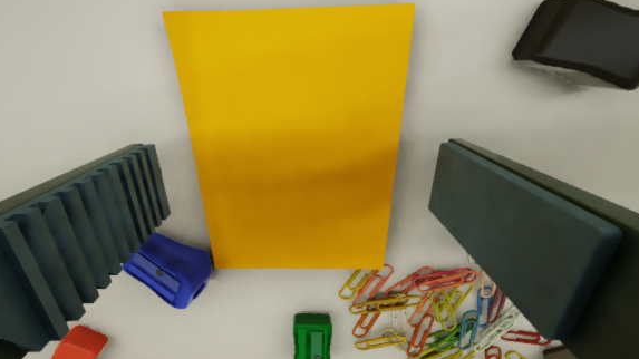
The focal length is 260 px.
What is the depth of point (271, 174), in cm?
10.2
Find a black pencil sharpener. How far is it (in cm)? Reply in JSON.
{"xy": [571, 38], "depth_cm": 7.7}
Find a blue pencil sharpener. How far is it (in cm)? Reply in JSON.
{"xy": [161, 269], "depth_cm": 10.9}
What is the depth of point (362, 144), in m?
0.096
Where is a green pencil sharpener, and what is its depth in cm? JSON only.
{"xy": [315, 340], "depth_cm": 13.0}
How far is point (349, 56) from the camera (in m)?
0.085
